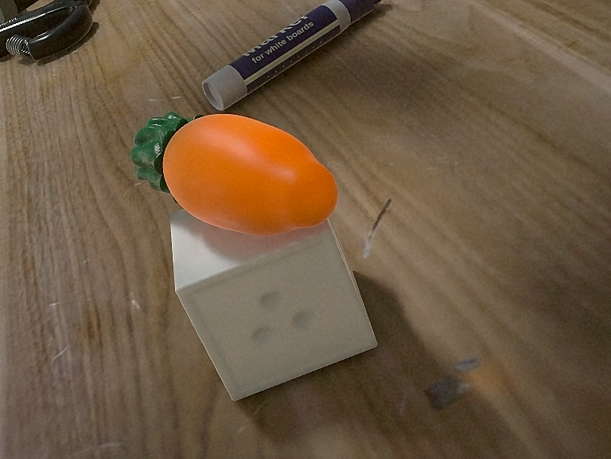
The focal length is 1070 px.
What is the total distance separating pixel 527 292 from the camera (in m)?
0.364

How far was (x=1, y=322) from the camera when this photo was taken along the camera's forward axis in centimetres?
47.3

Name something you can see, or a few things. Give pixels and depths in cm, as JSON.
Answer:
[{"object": "orange toy carrot", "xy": [243, 152], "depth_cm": 32.9}]

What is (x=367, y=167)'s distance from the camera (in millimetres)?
471

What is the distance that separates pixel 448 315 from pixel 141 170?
0.391 ft

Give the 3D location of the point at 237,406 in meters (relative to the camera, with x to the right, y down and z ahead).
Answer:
(-0.023, 0.061, 0.368)

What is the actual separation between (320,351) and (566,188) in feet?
0.385

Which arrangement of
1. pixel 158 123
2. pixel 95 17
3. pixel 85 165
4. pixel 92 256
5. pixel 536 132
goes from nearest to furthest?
pixel 158 123, pixel 536 132, pixel 92 256, pixel 85 165, pixel 95 17

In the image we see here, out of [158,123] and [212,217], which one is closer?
[212,217]

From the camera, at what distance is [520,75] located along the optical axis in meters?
0.492

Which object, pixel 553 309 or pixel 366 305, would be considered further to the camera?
pixel 366 305

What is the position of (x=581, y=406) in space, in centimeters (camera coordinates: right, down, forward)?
(8.1, 5.2, 31.3)

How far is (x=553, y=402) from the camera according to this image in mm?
318

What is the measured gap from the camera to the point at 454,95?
499 millimetres

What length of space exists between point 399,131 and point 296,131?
6.1 cm

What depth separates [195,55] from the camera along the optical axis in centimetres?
66.0

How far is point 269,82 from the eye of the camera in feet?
1.923

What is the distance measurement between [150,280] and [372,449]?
162mm
